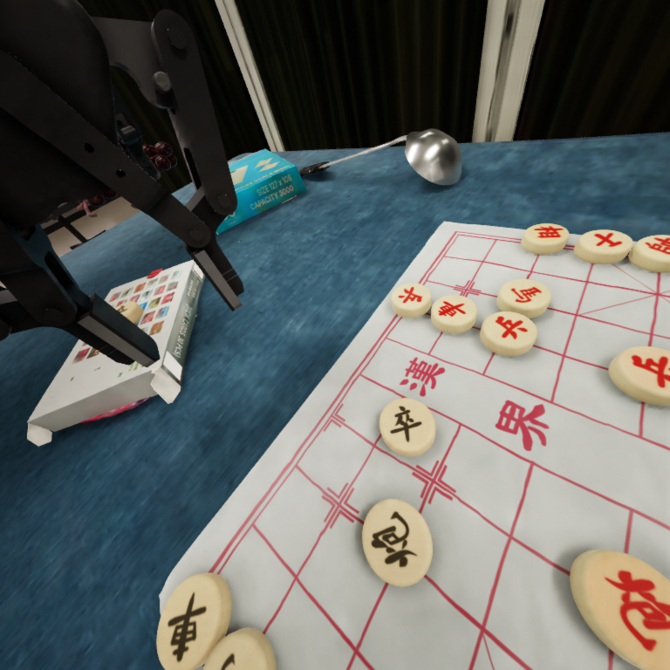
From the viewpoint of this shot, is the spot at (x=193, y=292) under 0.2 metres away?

no

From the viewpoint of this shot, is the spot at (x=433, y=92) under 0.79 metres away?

yes

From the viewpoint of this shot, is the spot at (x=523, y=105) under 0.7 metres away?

yes

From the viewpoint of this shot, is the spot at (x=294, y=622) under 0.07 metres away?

no

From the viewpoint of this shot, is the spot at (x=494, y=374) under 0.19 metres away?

yes

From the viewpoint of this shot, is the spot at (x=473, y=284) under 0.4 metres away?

yes

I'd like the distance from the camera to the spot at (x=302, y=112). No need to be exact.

about 0.55 metres

